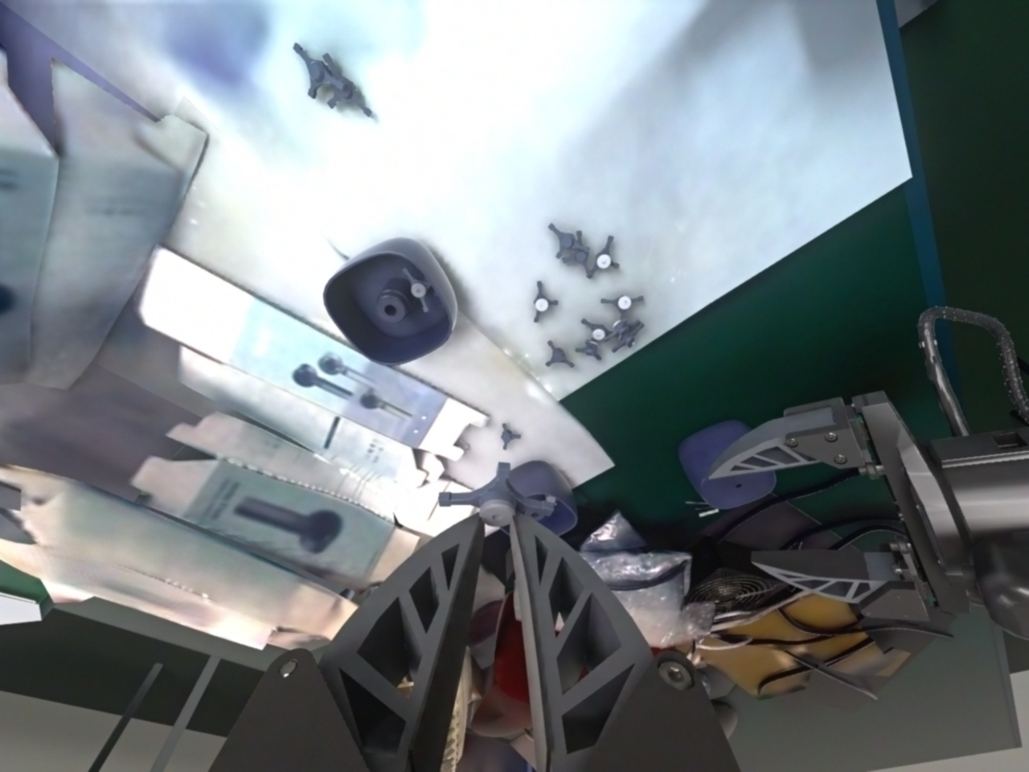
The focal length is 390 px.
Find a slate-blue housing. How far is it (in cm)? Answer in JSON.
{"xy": [379, 324], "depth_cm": 34.4}
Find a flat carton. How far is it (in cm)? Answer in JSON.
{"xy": [330, 381], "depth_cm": 36.8}
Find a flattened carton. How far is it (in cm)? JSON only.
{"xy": [110, 550], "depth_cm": 34.4}
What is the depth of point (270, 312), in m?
0.339
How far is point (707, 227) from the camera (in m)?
0.317
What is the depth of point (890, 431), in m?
0.216
